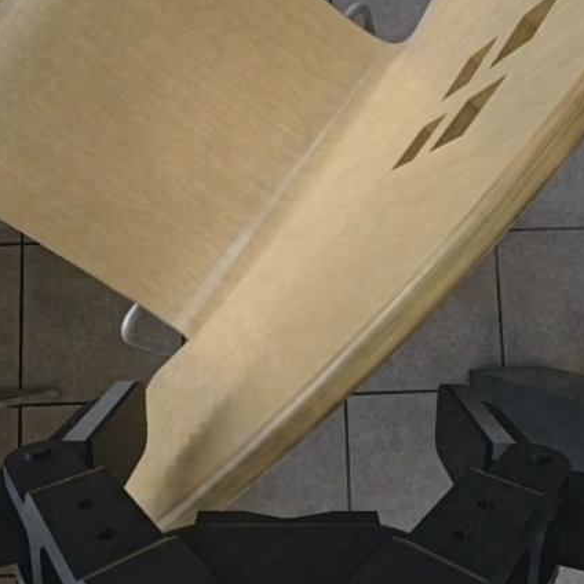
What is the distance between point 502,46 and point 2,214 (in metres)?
0.484

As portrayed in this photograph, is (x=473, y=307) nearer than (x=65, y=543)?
No

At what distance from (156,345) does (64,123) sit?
258 mm

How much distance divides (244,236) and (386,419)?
559 millimetres

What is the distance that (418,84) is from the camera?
0.284 meters

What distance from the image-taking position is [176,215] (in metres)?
0.514

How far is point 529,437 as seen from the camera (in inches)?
27.34

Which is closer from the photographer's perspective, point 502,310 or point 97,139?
point 97,139

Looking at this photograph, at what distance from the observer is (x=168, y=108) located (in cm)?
51.1

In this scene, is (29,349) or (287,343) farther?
(29,349)

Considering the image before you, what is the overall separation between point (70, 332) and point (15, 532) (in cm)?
91.6

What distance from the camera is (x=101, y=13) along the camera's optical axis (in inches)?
19.75

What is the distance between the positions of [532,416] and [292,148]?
19.33 inches

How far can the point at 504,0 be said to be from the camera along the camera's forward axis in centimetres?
21.6

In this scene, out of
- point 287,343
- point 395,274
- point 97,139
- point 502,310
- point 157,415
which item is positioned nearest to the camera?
point 395,274

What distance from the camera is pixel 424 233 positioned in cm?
11.8

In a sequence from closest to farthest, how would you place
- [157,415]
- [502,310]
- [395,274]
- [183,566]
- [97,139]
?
[183,566], [395,274], [157,415], [97,139], [502,310]

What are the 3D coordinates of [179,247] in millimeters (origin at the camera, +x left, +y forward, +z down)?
(115, 514, -46)

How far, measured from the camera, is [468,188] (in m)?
0.114

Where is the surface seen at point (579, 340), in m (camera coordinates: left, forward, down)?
(-0.544, 0.933, 0.092)

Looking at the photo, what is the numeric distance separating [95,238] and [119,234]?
2.3 cm

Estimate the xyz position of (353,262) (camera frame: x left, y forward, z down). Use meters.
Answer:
(-0.019, 0.157, -0.009)

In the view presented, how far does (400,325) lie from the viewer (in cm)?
10.5
